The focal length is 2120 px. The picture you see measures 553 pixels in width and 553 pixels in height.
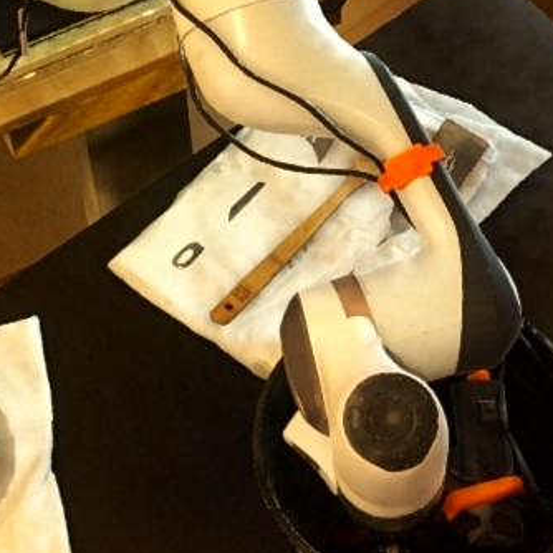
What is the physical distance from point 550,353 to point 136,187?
86.7 cm

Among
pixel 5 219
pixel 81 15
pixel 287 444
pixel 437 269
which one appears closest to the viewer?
pixel 437 269

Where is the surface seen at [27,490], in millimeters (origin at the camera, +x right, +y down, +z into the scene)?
(-228, 196, 1933)

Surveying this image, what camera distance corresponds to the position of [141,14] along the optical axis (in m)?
2.222

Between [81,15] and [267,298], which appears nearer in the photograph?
[267,298]

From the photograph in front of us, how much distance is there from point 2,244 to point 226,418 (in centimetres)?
96.3

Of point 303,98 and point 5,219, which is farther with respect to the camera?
point 5,219

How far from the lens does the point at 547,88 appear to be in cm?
219.2

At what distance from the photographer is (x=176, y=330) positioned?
2.053 m

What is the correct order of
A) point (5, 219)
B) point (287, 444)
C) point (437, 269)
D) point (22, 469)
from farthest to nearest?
1. point (5, 219)
2. point (22, 469)
3. point (287, 444)
4. point (437, 269)

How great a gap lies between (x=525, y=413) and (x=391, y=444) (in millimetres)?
305

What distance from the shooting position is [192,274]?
6.786 ft

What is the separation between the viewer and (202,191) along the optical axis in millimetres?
2114

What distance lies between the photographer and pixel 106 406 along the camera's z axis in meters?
2.011

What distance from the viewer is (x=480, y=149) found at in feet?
6.800

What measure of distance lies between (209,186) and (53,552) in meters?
0.418

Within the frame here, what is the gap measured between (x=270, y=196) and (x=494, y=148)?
227 millimetres

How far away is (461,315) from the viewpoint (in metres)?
1.578

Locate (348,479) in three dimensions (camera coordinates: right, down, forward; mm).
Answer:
(53, 150, 1569)

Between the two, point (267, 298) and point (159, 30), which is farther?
point (159, 30)

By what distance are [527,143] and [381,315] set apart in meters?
0.608

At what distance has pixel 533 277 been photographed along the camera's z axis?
2.074 meters

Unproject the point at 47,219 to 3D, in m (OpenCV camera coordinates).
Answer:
(-0.315, -0.079, 2.909)
